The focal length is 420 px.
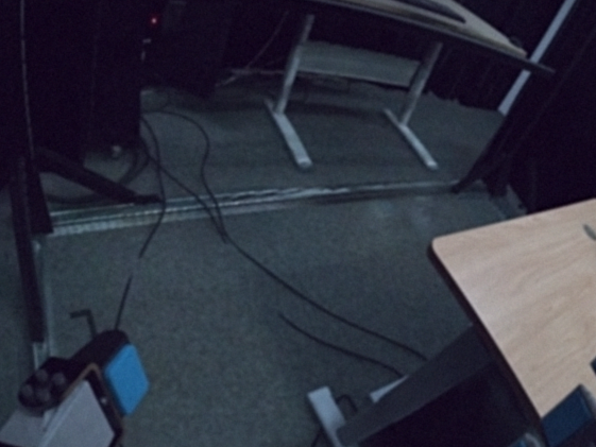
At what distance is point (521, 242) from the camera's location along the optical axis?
666mm

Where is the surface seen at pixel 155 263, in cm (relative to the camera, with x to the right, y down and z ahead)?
(-41.1, 11.4, 115.0)

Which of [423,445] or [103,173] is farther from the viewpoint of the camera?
[103,173]

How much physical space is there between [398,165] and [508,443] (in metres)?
1.315

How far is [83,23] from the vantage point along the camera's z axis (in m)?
0.983

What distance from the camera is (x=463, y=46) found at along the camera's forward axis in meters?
1.267

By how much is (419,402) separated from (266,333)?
538 millimetres

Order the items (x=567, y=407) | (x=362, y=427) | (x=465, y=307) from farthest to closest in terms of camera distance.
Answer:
1. (x=362, y=427)
2. (x=465, y=307)
3. (x=567, y=407)

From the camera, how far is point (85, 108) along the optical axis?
1195mm

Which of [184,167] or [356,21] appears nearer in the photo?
[356,21]

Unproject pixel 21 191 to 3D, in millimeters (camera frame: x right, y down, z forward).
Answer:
(-650, -83, 833)

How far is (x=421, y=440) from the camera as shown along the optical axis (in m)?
1.025

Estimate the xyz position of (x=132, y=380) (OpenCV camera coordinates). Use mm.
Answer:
(-59, 56, 133)

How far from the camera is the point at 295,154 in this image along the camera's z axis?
65.75 inches

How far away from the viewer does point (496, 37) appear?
4.924 ft

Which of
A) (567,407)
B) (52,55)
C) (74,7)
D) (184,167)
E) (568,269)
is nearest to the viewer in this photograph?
(567,407)

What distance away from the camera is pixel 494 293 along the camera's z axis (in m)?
0.551

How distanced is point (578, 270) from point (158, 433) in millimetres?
964

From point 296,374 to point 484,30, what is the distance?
1524 mm

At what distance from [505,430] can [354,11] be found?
52.90 inches

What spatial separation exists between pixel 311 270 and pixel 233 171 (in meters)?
0.491

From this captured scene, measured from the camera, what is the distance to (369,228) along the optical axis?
1.555 meters

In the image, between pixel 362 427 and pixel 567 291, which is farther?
pixel 362 427
